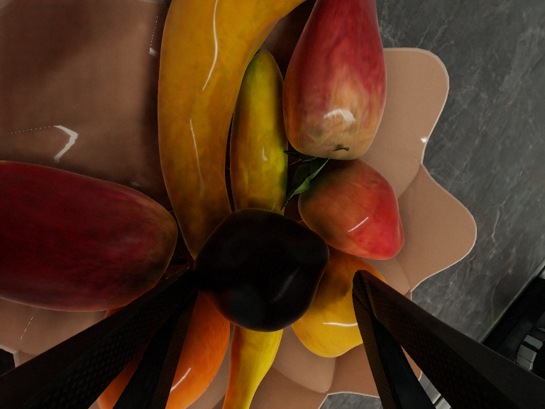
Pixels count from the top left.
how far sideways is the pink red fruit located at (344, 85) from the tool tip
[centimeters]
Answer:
right 2.7 cm
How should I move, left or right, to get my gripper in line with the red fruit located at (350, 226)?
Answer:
right
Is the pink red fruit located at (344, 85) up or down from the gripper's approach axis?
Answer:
up
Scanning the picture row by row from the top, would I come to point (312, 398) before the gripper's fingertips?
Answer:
no
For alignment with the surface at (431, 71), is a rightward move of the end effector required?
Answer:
yes
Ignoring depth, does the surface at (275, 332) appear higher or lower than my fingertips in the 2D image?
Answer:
lower
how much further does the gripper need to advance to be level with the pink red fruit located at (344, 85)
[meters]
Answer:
0.021 m
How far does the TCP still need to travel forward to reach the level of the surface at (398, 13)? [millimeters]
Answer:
155 mm
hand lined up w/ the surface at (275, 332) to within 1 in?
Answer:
no
